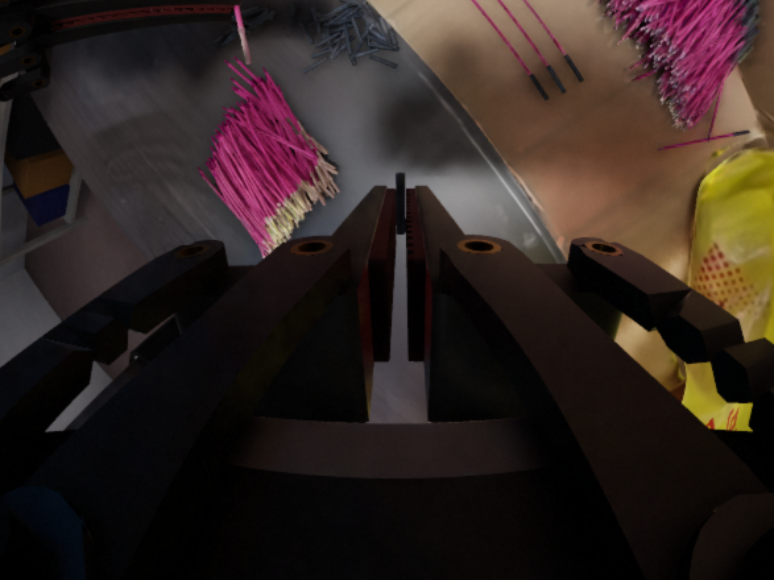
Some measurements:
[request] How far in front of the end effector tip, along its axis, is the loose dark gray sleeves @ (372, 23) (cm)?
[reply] The loose dark gray sleeves @ (372, 23) are 12 cm ahead.
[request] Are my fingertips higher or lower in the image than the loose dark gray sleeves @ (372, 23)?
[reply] The fingertips are lower in the image.
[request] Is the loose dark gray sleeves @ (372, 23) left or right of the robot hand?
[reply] Left, as far as I can tell.
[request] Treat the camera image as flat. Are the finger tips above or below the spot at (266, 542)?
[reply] The finger tips appear above the spot at (266, 542) in the camera image.
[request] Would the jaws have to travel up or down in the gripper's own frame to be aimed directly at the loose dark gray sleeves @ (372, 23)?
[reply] To aim directly at the loose dark gray sleeves @ (372, 23), the end effector must shift, in its own frame, up.
